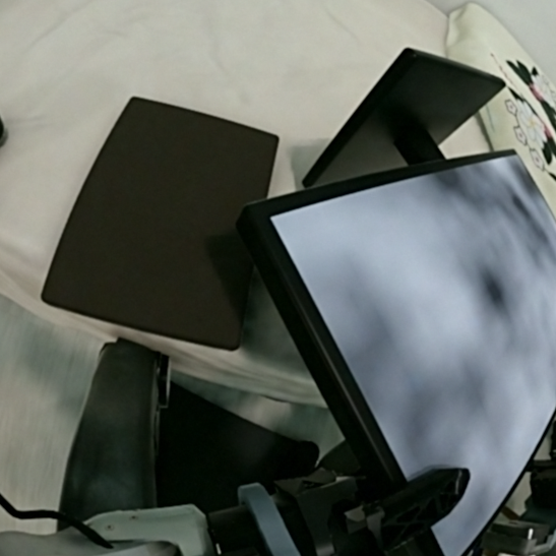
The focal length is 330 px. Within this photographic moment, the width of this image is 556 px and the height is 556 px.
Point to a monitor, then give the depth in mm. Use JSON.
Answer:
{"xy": [464, 247], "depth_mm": 209}

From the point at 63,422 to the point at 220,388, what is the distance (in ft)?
1.122

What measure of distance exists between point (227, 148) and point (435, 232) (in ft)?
0.597

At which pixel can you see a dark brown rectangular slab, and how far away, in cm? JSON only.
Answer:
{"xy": [182, 264], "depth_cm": 23.0}

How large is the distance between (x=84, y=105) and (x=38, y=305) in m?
0.238

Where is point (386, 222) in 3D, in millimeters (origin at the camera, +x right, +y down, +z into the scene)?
(64, -33, 187)

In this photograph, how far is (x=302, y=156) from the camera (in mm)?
320

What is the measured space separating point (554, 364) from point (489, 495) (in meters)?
0.145

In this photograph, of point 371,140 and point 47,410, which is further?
point 47,410

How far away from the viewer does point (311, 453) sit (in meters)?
0.630

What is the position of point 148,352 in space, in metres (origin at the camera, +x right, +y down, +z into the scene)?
(-0.141, 0.081, 0.340)

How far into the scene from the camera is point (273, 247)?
0.506 ft

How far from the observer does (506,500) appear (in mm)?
153

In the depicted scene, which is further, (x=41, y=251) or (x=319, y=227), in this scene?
(x=41, y=251)

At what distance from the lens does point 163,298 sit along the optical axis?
0.219m

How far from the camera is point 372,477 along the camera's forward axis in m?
0.144

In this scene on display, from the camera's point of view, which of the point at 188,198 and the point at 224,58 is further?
the point at 224,58

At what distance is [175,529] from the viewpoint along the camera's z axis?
0.332 ft

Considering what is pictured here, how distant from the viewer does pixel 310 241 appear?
6.38 inches
